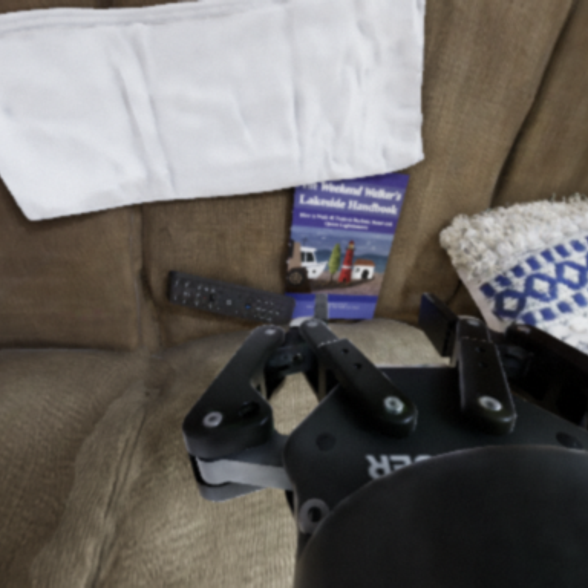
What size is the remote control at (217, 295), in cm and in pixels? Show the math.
Actual span ≈ 17.6 cm
Edge pixels: (166, 285), (292, 312)
Apparent span = √((292 − 166)² + (312 − 285)²) = 129 px
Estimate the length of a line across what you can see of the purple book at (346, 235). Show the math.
Actual span ≈ 21.5 cm
Edge pixels: (339, 318), (352, 177)
Apparent span = √((352 − 339)² + (318 − 177)²) = 142 px
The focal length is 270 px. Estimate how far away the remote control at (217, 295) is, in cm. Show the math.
Distance from the camera = focal length × actual span ÷ apparent span = 270 × 17.6 ÷ 129 = 36.8 cm
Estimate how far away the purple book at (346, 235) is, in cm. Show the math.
Distance from the camera = focal length × actual span ÷ apparent span = 270 × 21.5 ÷ 142 = 40.9 cm
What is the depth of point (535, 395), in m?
0.11
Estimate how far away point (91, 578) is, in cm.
23.9
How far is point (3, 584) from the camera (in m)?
0.21
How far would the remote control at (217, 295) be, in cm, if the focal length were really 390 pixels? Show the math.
Distance from the camera = focal length × actual span ÷ apparent span = 390 × 17.6 ÷ 129 = 53.2 cm
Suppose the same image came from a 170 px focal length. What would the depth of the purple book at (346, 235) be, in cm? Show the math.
Distance from the camera = focal length × actual span ÷ apparent span = 170 × 21.5 ÷ 142 = 25.7 cm
